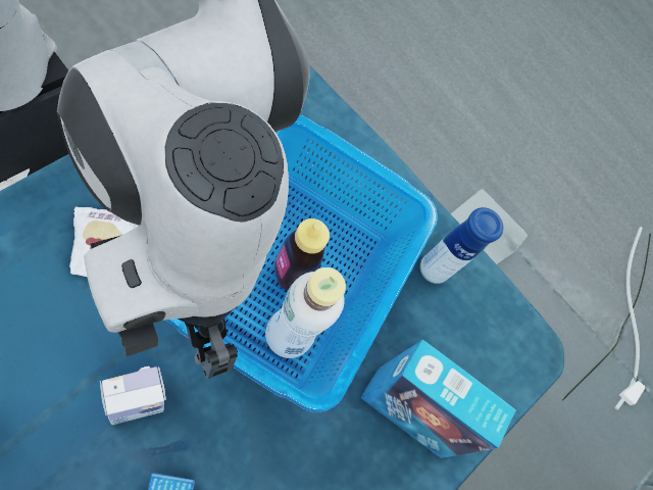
The white drink bottle seen at (x=282, y=329) lies at a distance from pixel (x=257, y=141) of about 46cm.
The estimated depth of the small box seen at (x=137, y=389) from the camera is 73cm.
In this image, the depth of pixel (x=262, y=128) is roughly 37cm.
The estimated depth of the blue basket seen at (x=389, y=257) from the camera is 91cm.
The estimated depth of pixel (x=271, y=366) from the camera is 86cm.
The photo places the spray can seen at (x=460, y=254) at a depth of 87cm.
From where the picture was taken, the white drink bottle seen at (x=282, y=329) is about 79cm away.
